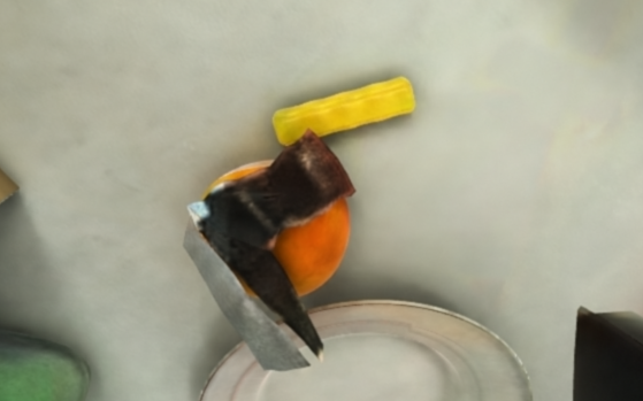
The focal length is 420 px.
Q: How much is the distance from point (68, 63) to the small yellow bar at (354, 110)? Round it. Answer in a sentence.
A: I get 11 centimeters.
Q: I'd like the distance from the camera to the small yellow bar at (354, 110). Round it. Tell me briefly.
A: Maybe 15 centimeters.
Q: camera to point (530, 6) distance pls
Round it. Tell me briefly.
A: Looks like 15 centimeters.
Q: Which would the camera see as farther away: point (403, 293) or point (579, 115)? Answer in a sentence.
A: Point (403, 293) is further.
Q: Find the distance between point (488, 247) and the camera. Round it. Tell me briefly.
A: 20 centimeters, roughly.
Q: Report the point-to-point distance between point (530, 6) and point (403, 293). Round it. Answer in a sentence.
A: They're about 13 centimeters apart.
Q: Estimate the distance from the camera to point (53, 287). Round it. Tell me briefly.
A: 19 centimeters.
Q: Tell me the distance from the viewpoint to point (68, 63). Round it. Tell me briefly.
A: 15 centimeters.
